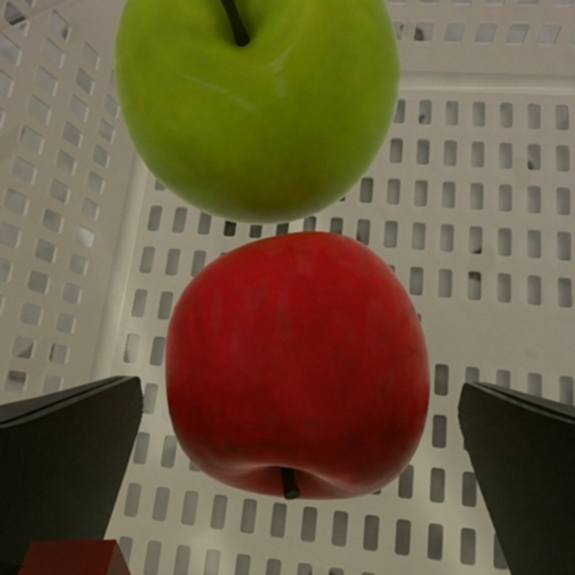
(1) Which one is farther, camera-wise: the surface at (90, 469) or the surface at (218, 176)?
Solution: The surface at (218, 176).
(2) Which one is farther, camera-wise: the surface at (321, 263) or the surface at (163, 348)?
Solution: The surface at (163, 348).
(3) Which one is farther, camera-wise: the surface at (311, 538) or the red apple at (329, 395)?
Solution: The surface at (311, 538).
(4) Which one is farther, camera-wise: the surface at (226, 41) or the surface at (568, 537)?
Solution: The surface at (226, 41).
